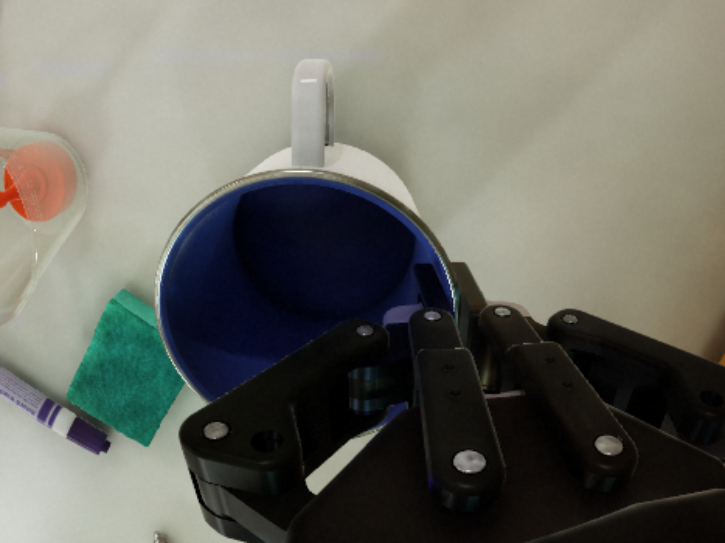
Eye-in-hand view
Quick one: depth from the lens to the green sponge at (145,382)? 25 cm
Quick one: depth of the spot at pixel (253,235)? 23 cm
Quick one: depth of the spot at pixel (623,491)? 7 cm
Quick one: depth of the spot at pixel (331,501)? 7 cm
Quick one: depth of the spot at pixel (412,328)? 12 cm
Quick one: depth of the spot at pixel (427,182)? 24 cm
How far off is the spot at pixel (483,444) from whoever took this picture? 8 cm
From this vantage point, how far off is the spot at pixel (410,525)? 7 cm
